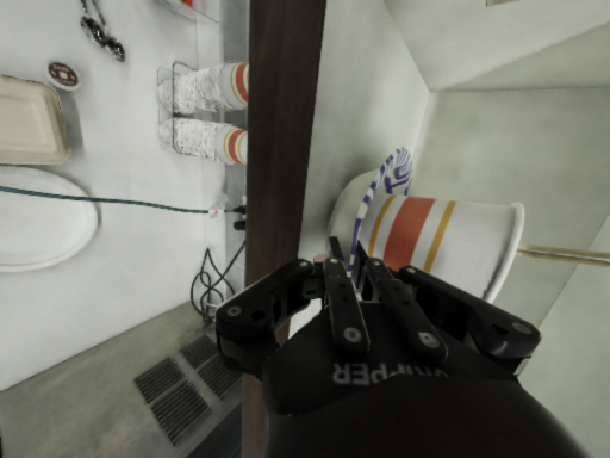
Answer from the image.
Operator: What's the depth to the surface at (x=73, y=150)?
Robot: Roughly 50.0 cm.
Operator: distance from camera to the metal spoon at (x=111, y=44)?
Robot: Roughly 49.8 cm.
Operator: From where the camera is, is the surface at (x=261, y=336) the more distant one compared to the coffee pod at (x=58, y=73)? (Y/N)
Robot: N.
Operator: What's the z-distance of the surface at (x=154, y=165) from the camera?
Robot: Roughly 63.8 cm.
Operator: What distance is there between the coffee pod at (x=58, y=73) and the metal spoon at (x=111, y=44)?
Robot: Roughly 14.4 cm.
